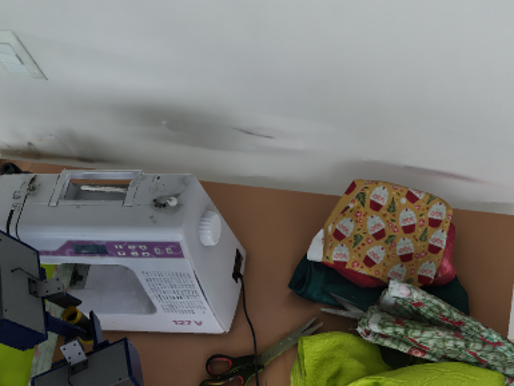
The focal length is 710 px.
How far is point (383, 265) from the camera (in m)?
1.260
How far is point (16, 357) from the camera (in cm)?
129.4
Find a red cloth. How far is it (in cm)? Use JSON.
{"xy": [442, 273], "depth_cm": 123.1}
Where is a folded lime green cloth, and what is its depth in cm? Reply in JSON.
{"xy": [313, 366], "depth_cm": 123.3}
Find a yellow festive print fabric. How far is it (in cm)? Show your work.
Pixel: (386, 245)
Edge pixels: (330, 215), (444, 248)
Size in the image = √((444 - 330)² + (248 - 215)²) = 119 px
True size ≈ 21.6 cm
Distance from the camera = focal length × true size / size in the image = 710 × 21.6 / 119 = 128.9 cm
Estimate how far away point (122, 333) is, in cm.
133.5
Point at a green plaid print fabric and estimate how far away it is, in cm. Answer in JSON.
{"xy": [397, 311], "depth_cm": 122.4}
